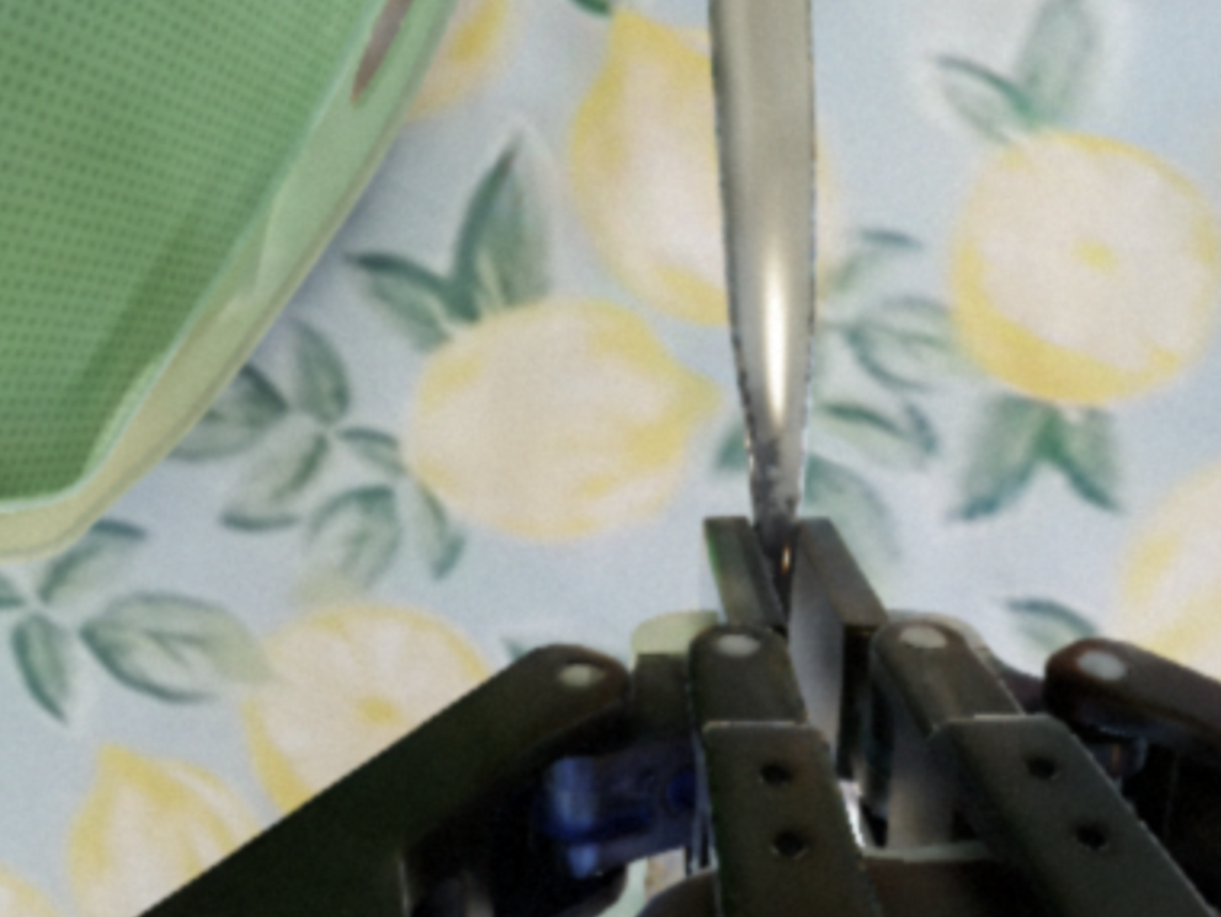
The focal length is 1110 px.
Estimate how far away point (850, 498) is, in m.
0.310
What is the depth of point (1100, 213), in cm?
30.4
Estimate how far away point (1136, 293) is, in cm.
30.7
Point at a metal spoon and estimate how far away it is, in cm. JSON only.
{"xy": [780, 222], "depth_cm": 16.4}
